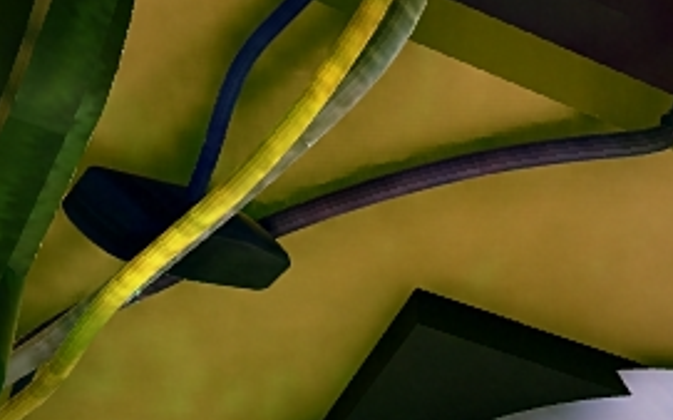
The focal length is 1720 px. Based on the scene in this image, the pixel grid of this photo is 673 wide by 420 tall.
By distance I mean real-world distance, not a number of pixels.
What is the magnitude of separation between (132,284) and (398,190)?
57 mm

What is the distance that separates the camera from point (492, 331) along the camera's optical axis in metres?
0.35

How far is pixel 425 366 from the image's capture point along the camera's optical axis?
35.2 cm

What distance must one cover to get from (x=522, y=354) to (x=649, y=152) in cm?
5.8

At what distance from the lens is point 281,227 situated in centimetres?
33.1

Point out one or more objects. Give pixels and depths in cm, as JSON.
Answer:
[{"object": "thick dark cable", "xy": [371, 195], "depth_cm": 32.5}]

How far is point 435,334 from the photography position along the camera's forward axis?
1.133ft

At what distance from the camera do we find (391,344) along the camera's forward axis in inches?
13.91

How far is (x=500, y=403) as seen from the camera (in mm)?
360

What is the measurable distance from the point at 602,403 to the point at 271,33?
0.374 feet

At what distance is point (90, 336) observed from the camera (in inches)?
12.05

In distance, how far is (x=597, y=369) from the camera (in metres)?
0.36

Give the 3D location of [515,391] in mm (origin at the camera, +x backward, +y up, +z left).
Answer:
(-357, -38, -37)

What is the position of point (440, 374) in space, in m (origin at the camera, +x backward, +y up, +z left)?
(-0.354, -0.034, -0.021)
